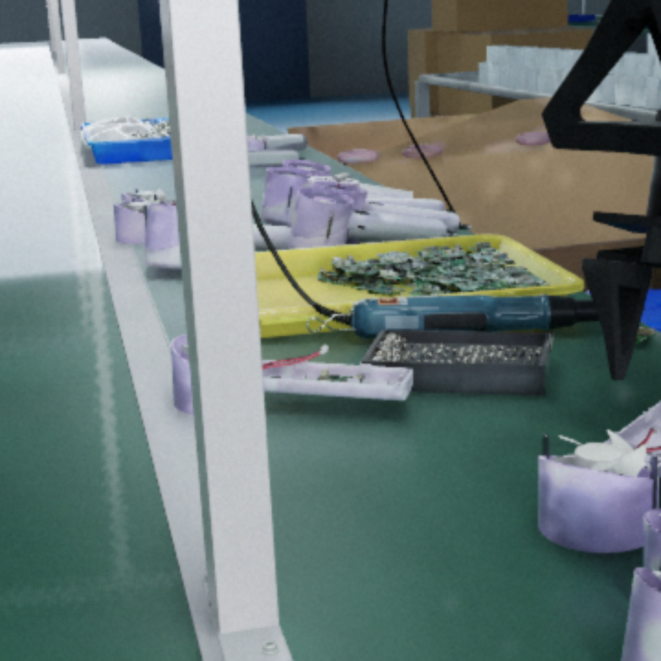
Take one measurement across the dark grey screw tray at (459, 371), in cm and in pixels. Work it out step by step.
True size ≈ 13.6 cm
Edges: (362, 359), (548, 364)
Size in pixels = √((548 - 362)² + (364 - 359)²) = 186 px
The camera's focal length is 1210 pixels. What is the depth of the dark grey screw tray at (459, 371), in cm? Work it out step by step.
Depth = focal length × true size / size in pixels = 1210 × 13.6 / 186 = 88.5 cm
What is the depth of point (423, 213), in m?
1.399
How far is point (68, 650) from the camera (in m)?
0.565
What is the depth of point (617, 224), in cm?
74.9
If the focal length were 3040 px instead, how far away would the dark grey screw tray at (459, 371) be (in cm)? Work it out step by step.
Depth = focal length × true size / size in pixels = 3040 × 13.6 / 186 = 222.3 cm
